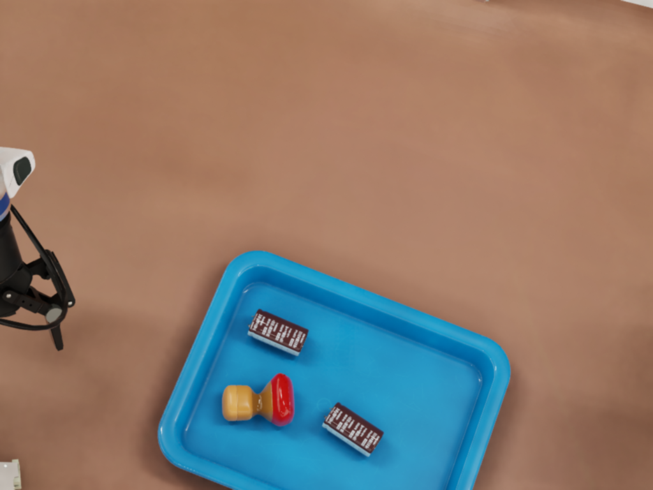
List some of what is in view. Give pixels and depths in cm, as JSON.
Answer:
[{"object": "electrolytic capacitor", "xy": [295, 339], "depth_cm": 184.3}, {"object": "dark brown cylinder", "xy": [339, 417], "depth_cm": 181.4}]

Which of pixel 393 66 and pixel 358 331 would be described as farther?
pixel 393 66

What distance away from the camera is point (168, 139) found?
1.958m

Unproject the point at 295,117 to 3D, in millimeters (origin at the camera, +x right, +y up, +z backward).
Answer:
(-36, 151, -1989)

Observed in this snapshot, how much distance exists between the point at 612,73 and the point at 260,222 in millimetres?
482

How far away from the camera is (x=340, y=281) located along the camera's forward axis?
187.4 centimetres

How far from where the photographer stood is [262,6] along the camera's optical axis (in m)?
2.042

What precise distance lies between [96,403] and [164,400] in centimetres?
7.3

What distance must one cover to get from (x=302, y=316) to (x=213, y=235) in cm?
13.8

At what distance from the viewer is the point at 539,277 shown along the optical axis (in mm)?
1946

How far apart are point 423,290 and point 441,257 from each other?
0.155ft

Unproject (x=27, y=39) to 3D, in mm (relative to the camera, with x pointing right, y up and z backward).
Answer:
(-352, 241, -1986)

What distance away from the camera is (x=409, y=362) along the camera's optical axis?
1.883 metres

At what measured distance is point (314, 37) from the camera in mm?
2033

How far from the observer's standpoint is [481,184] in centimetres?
198.3

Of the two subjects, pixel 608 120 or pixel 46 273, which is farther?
pixel 608 120

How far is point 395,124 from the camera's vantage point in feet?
6.563

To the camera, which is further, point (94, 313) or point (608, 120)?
point (608, 120)
